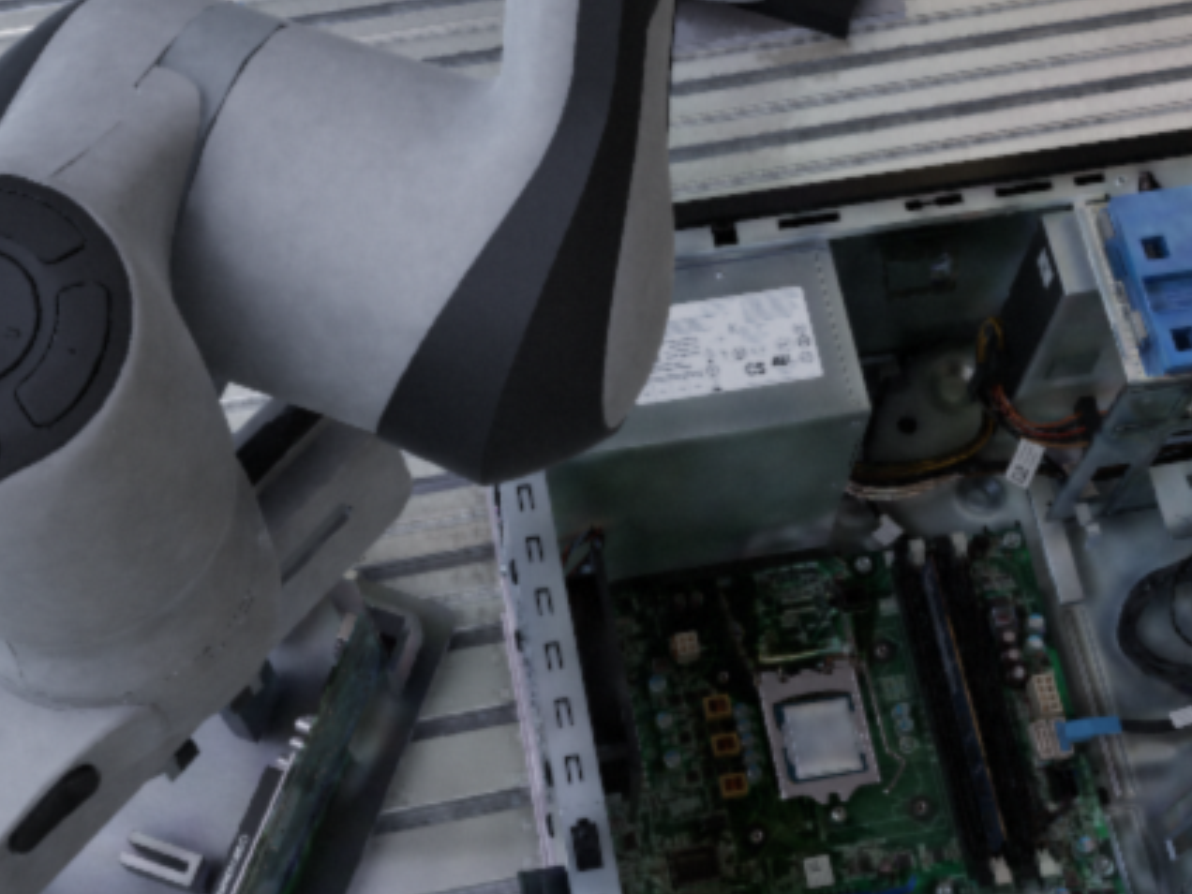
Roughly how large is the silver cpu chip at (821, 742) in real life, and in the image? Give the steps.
True size ~ 3.6 cm
Endpoints: (813, 700), (828, 778)
Size in pixels = sqrt((828 - 813)**2 + (778 - 700)**2) = 79 px
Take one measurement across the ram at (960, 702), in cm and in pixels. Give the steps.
True size ~ 13.5 cm
Endpoints: (924, 562), (999, 848)
Size in pixels = sqrt((999 - 924)**2 + (848 - 562)**2) = 296 px
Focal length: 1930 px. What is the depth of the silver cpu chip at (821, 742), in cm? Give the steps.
Depth = focal length * true size / size in pixels = 1930 * 3.6 / 79 = 87.9 cm
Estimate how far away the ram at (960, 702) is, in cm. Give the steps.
Depth = focal length * true size / size in pixels = 1930 * 13.5 / 296 = 88.0 cm
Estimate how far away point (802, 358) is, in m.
0.796
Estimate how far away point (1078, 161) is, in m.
0.817
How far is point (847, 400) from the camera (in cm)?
78.9
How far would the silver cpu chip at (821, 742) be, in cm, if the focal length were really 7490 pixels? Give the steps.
Depth = focal length * true size / size in pixels = 7490 * 3.6 / 79 = 341.3 cm
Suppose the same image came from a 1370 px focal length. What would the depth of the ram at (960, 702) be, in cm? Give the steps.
Depth = focal length * true size / size in pixels = 1370 * 13.5 / 296 = 62.5 cm
